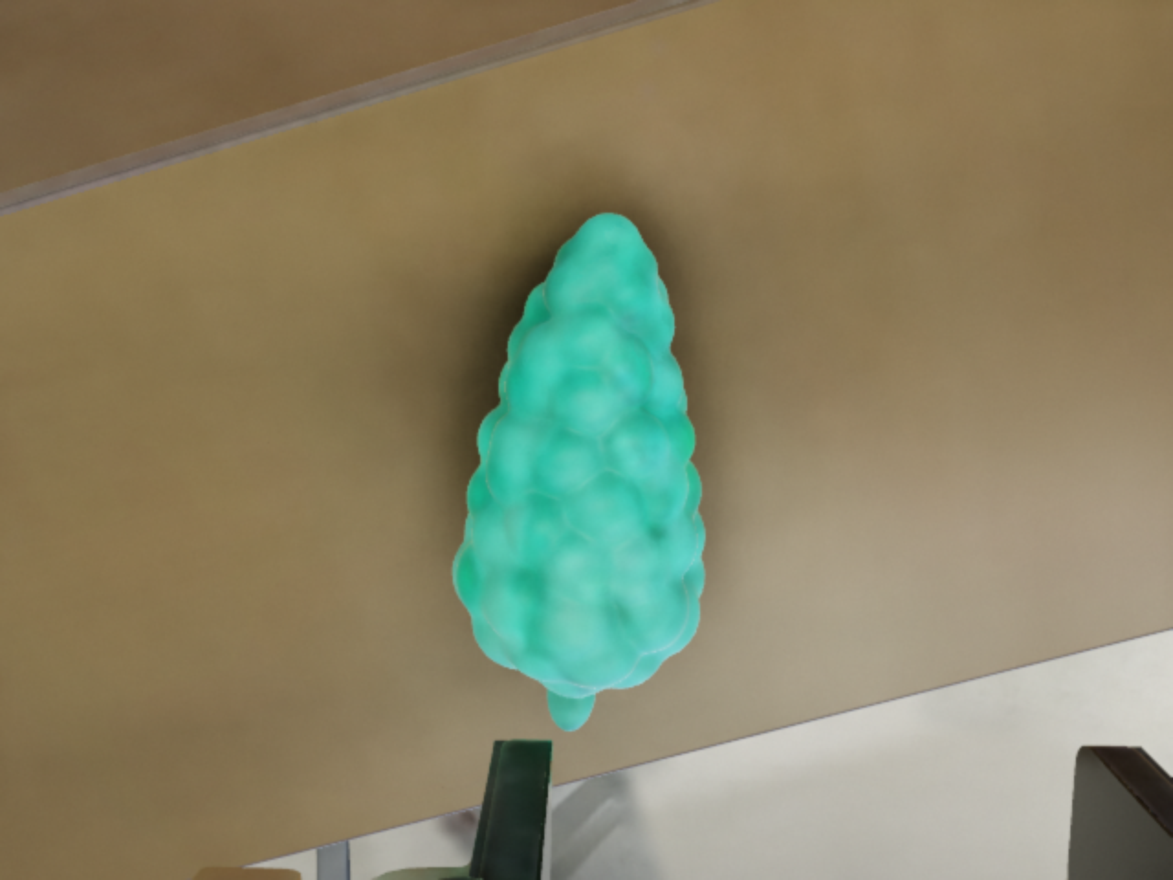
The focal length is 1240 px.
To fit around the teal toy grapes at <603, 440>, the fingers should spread 3.7 cm.
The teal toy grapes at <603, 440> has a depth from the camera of 19.3 cm.
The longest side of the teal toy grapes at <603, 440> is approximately 8.7 cm.
